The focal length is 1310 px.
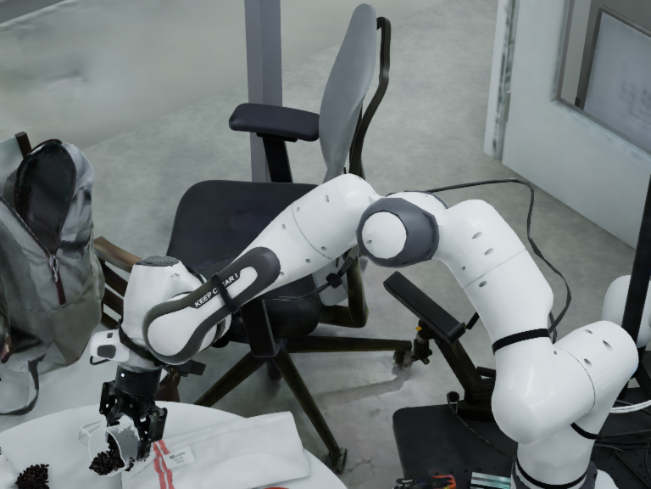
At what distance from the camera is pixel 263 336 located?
2.989 metres

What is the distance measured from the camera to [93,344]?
7.042 feet

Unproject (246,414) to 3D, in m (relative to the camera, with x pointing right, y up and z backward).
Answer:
(-0.208, -0.447, -3.443)

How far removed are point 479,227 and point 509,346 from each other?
177 millimetres

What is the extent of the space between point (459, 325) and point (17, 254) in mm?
918

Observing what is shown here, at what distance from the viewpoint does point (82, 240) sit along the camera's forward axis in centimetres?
264.0

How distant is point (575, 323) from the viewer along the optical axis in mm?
3706

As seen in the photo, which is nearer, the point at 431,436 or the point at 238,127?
the point at 431,436

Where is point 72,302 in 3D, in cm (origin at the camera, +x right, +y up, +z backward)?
(-52.3, -12.0, -270.6)

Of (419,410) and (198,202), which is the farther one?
(198,202)

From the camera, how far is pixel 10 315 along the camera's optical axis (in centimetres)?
280.0

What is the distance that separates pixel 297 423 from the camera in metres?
3.421

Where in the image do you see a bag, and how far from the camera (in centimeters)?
(50, 210), 262.5 centimeters

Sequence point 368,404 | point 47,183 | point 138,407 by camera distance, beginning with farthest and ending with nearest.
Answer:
point 368,404, point 47,183, point 138,407

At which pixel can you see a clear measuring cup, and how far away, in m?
(125, 446), 2.180 m

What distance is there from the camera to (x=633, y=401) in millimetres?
2411

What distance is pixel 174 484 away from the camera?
2.302m

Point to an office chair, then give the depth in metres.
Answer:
(208, 247), 3.189 metres

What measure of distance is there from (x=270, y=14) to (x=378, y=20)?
1.351ft

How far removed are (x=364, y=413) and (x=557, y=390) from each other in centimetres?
163.8
